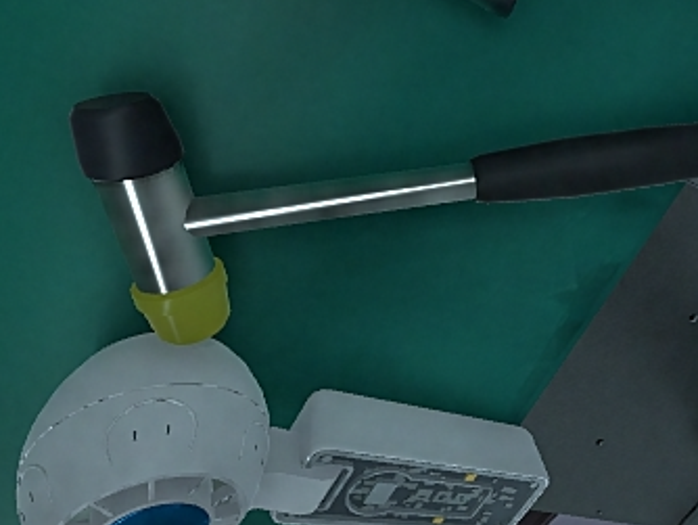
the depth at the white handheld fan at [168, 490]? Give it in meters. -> 0.164
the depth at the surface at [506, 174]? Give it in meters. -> 0.151
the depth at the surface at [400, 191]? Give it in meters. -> 0.157
